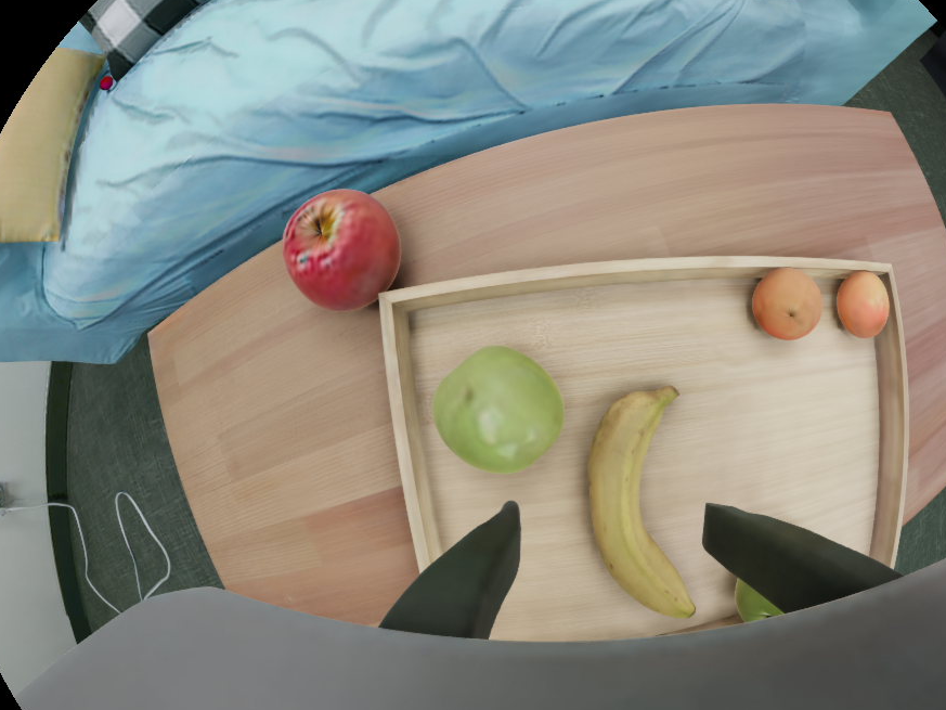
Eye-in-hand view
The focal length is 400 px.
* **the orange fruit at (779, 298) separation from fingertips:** 19.1 centimeters
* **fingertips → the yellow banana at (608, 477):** 8.4 centimeters
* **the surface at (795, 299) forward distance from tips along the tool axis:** 7.5 centimeters
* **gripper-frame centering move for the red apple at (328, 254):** left 14.4 centimeters; up 12.4 centimeters
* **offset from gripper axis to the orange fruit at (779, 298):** right 13.4 centimeters; up 10.9 centimeters
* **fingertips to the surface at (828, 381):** 25.4 centimeters
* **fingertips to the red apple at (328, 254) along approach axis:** 4.9 centimeters
